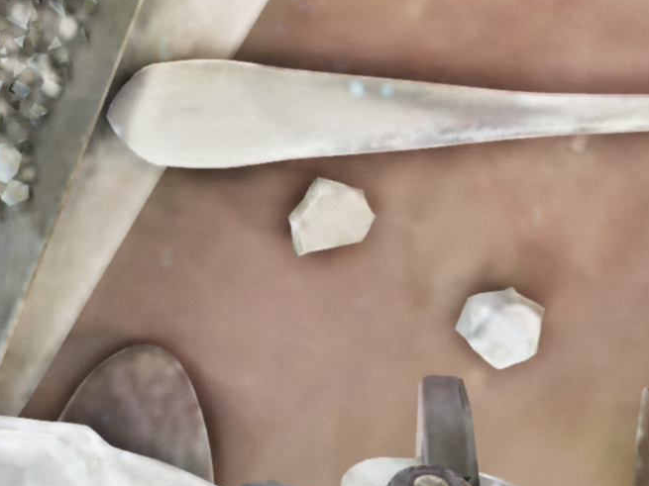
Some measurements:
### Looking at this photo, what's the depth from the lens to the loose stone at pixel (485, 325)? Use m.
Roughly 0.207 m.

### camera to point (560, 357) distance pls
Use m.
Roughly 0.215 m.

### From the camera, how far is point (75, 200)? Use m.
That's 0.212 m.

